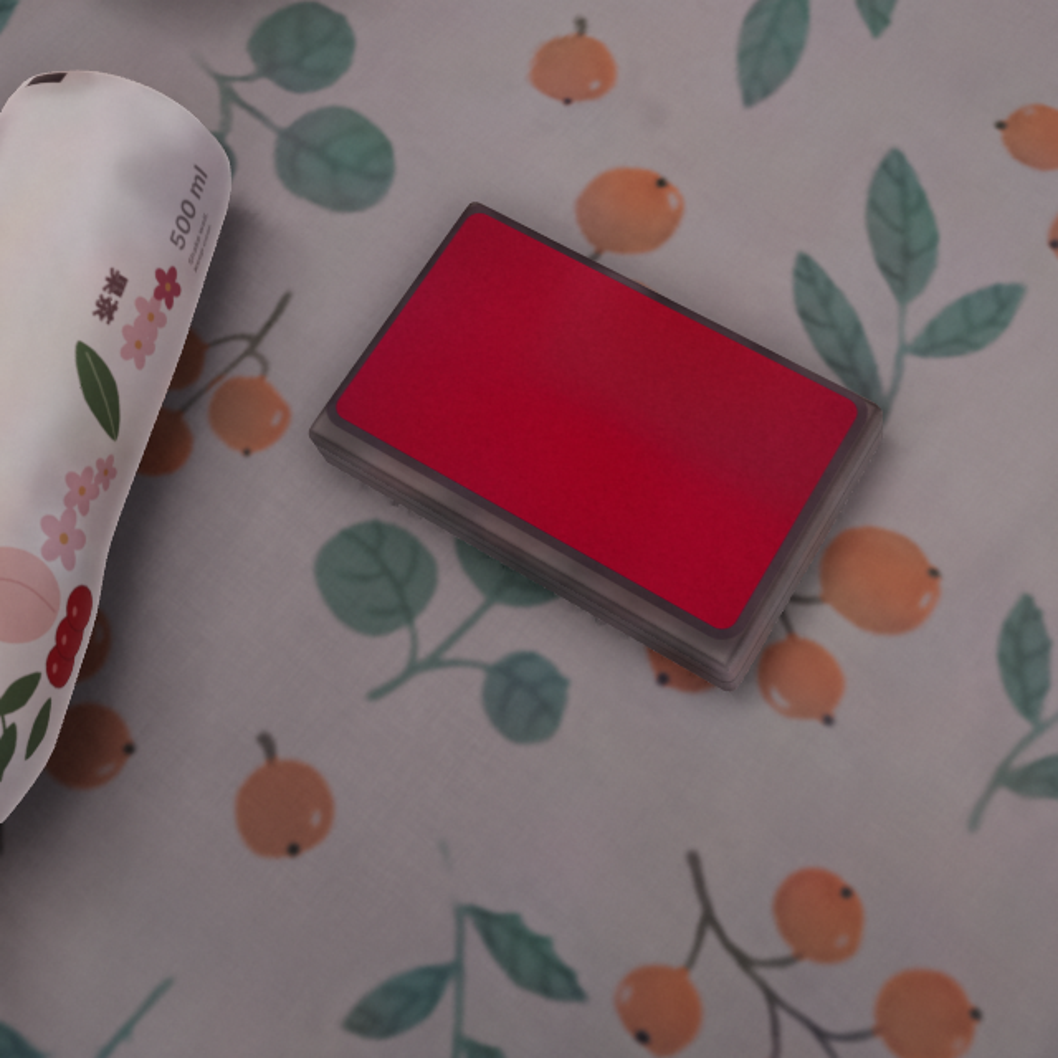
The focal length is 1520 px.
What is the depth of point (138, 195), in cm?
36.7
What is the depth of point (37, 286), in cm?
35.3
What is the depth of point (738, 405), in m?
0.38
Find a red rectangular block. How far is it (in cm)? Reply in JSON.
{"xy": [655, 432], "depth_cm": 38.0}
